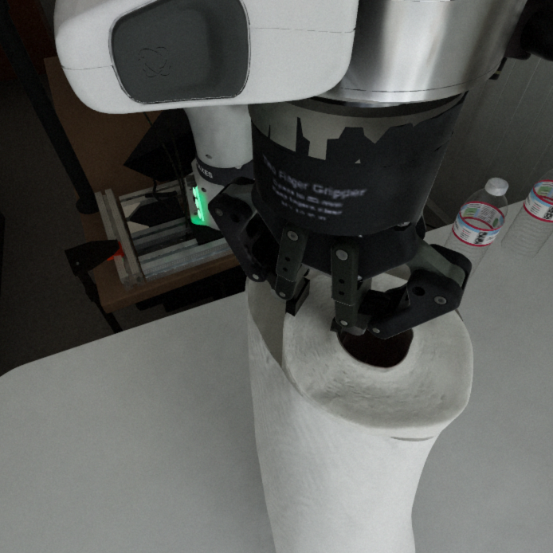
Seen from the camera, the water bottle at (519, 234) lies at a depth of 0.69 m.
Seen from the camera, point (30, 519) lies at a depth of 0.47 m.
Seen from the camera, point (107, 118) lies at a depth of 1.14 m.
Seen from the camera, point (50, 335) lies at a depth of 1.49 m.
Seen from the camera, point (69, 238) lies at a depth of 1.83 m.
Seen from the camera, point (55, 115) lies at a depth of 0.73 m.
